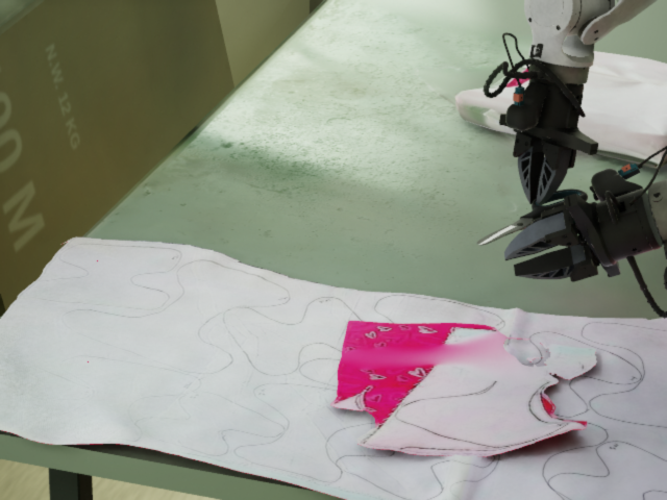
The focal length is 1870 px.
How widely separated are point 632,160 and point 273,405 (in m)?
0.908

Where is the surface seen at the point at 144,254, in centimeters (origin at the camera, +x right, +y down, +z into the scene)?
(-24.9, 0.6, 246.0)

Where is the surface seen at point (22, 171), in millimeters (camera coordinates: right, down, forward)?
(-636, -161, 3823)

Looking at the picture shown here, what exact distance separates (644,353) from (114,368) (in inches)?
24.93

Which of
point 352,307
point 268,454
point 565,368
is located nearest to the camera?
point 268,454

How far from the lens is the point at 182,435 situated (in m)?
2.029

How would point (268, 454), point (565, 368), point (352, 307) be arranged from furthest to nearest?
point (352, 307) > point (565, 368) > point (268, 454)

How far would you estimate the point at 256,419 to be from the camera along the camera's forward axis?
2.083 metres

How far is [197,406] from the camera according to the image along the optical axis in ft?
6.900

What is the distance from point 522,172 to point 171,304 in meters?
0.484

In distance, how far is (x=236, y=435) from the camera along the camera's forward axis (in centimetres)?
204.0

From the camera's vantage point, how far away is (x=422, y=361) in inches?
86.95

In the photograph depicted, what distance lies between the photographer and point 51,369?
217.5cm

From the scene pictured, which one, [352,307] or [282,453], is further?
[352,307]

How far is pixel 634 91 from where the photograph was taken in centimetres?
295.5

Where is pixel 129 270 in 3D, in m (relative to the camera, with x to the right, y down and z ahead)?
(-0.264, 0.026, 2.426)

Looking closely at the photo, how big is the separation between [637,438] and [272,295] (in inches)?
20.96

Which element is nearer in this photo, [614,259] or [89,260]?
[614,259]

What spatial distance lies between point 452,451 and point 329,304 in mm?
381

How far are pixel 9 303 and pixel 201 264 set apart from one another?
4.548 ft

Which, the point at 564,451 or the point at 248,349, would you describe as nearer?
the point at 564,451

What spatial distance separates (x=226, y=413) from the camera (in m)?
2.093

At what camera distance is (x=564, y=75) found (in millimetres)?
2334
